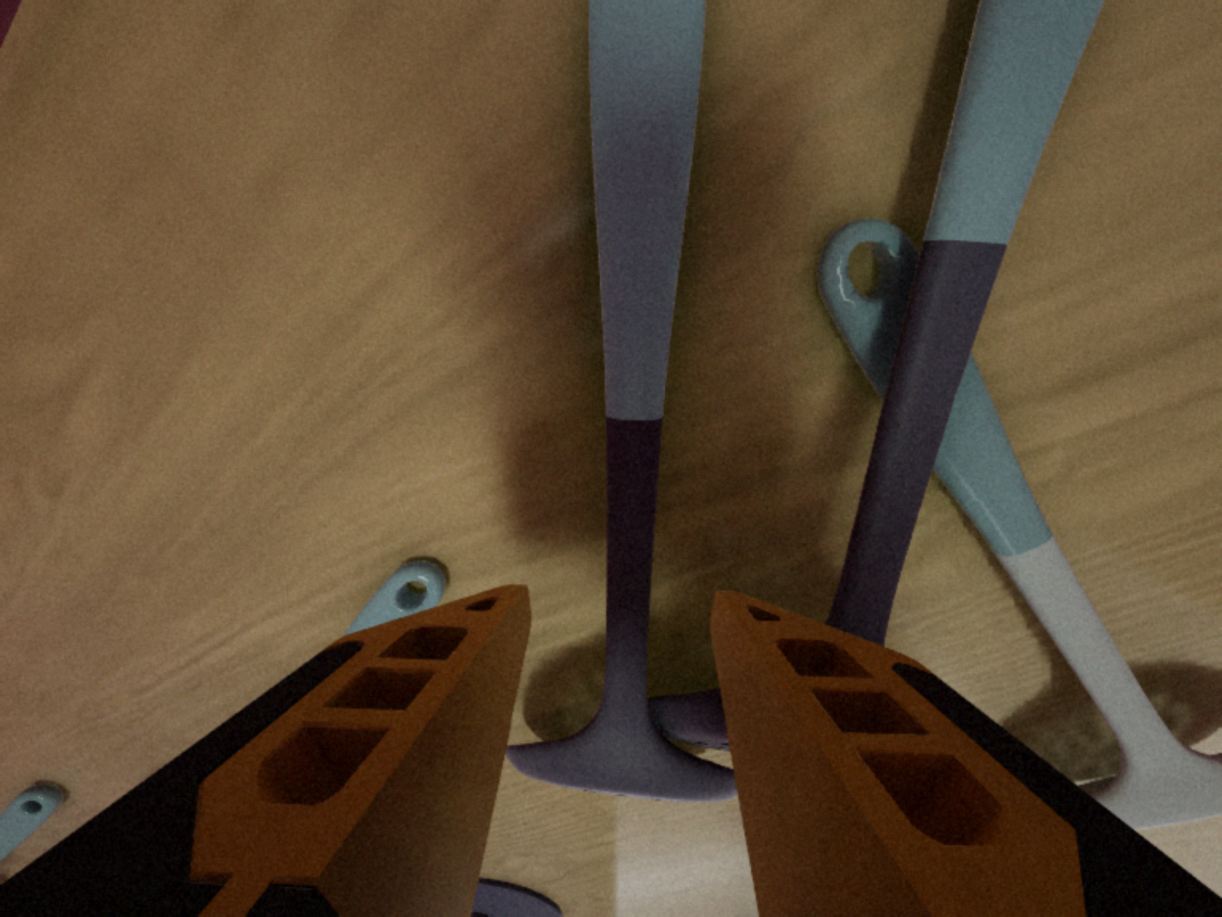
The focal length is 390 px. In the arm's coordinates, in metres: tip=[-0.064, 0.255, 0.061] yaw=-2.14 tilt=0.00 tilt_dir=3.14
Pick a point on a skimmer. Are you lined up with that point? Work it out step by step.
Skimmer: pixel (632, 74)
Where the gripper would land: (619, 545)
Offset right in the image ≈ 0.002 m
Offset up in the image ≈ 0.107 m
Image right, in the arm's axes = (cos(yaw), sin(yaw)) = (cos(-2.14), sin(-2.14)) = (-0.539, -0.842)
Image up, in the arm's axes = (-sin(yaw), cos(yaw)) = (0.842, -0.539)
Move = offset right × image right + offset up × image up = 0.002 × (-0.539, -0.842) + 0.107 × (0.842, -0.539) = (0.089, -0.059) m
New position = tip + move = (-0.064, 0.255) + (0.089, -0.059) = (0.025, 0.196) m
Distance to move = √(0.089² + (-0.059)²) = 0.107 m
Lined up (within 0.02 m)? 0.107 ≥ 0.02, so no
